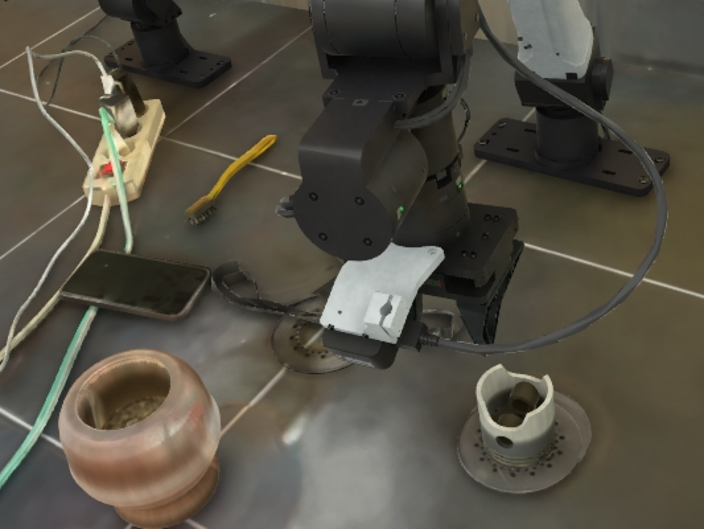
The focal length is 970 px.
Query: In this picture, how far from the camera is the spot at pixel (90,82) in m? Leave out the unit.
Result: 1.365
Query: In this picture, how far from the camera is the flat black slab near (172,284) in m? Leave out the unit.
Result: 0.960
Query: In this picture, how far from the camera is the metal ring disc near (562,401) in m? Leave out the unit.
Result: 0.772
